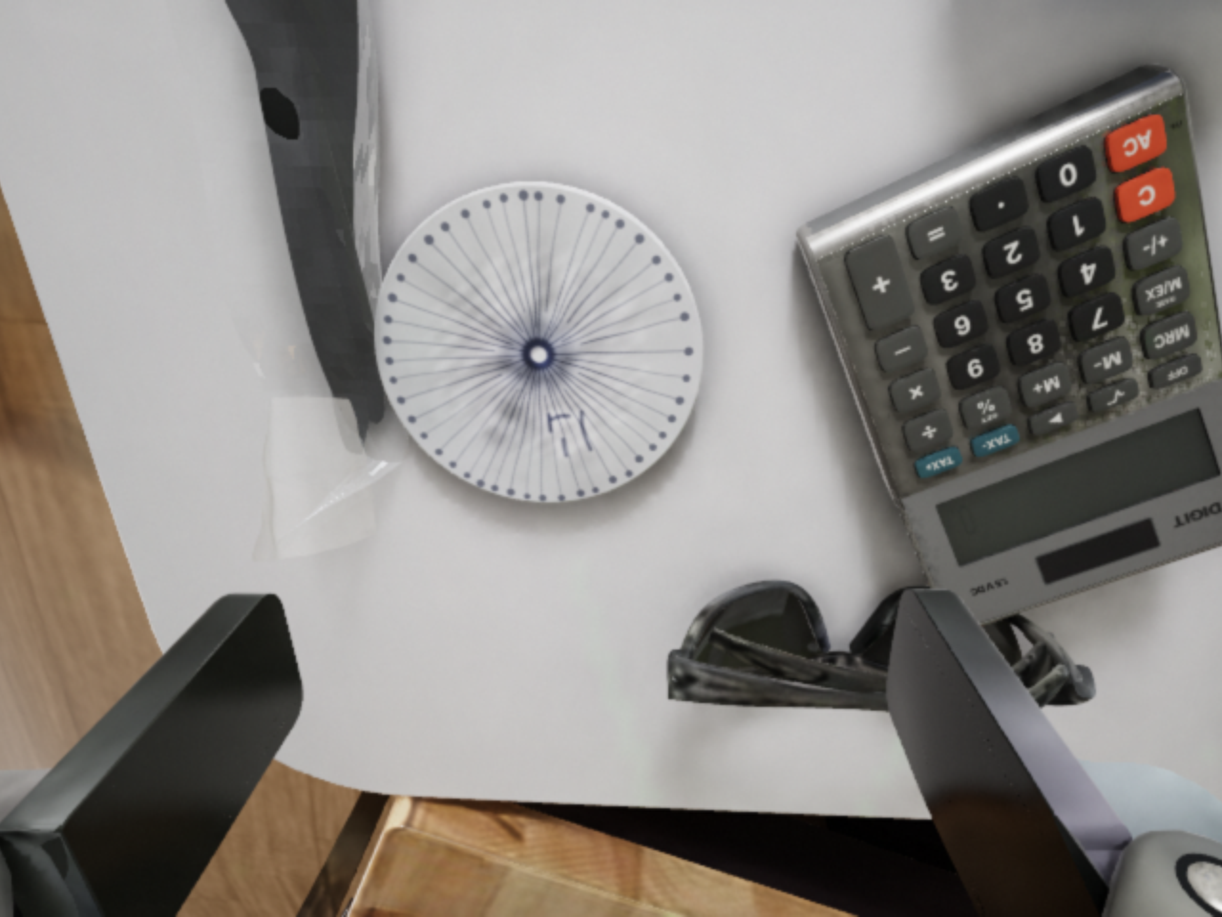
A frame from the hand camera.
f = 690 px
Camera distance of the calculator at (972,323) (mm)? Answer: 199mm
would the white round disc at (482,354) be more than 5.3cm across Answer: Yes
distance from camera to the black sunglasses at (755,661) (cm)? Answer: 21.2cm
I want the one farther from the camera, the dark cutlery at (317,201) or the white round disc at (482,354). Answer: The white round disc
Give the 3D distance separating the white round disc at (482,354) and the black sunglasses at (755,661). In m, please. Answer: 0.127m
